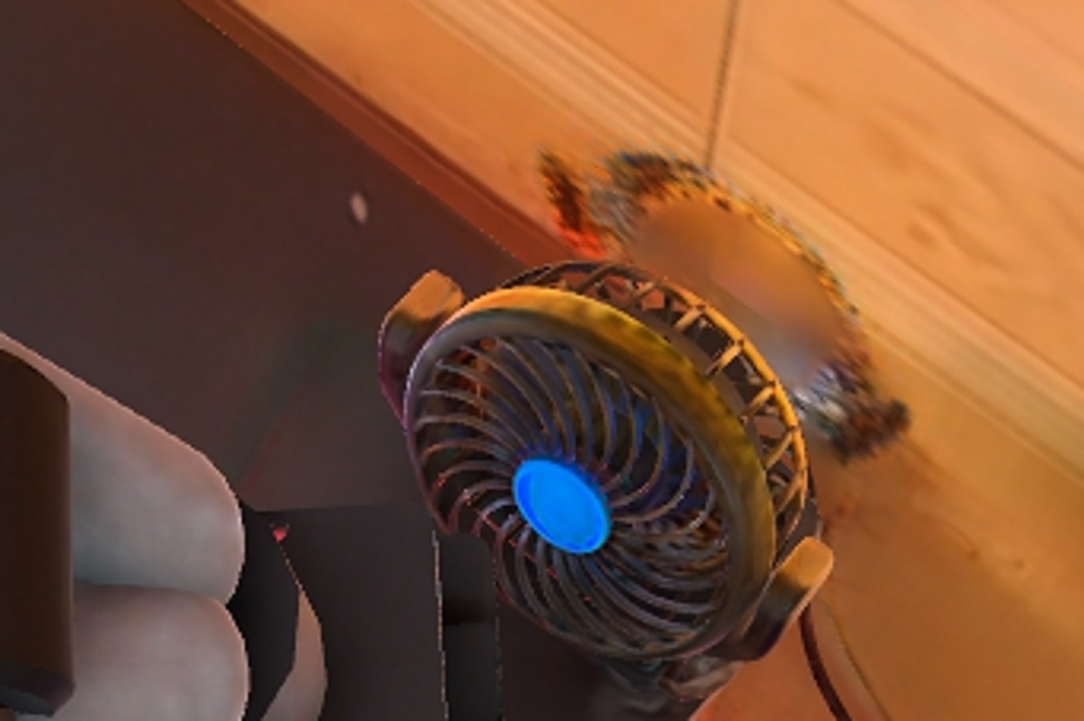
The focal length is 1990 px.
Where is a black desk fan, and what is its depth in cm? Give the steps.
Location: (643, 465)
Edge pixels: (479, 299), (775, 646)
Span in the image = sqrt((775 - 479)^2 + (646 - 299)^2) = 456 px
True span: about 11.5 cm
Distance = focal length * true span / span in the image = 1990 * 11.5 / 456 = 50.2 cm
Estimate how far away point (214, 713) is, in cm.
32.5
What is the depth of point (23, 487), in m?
0.28
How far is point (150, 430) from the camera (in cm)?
32.9
